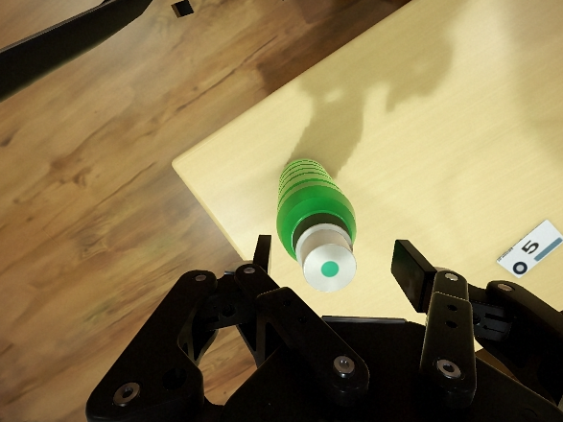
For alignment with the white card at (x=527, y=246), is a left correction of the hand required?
Nope
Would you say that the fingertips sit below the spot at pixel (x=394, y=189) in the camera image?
Yep.
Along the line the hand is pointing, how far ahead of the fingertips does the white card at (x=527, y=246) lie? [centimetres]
About 20.1 centimetres.
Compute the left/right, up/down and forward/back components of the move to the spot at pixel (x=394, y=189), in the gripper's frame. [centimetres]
It's 11.4 centimetres right, 1.5 centimetres down and 19.9 centimetres forward.
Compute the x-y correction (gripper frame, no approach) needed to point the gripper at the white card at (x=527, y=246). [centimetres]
Move 31.0 centimetres right and 9.9 centimetres down.
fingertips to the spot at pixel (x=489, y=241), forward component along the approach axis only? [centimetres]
About 20.2 centimetres along the axis.
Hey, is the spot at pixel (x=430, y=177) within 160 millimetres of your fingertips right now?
Nope
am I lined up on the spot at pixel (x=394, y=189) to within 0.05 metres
Nope
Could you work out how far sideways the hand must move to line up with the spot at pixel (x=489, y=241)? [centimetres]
25.7 centimetres right or so.
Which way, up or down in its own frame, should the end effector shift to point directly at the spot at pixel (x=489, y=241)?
You'd move down.
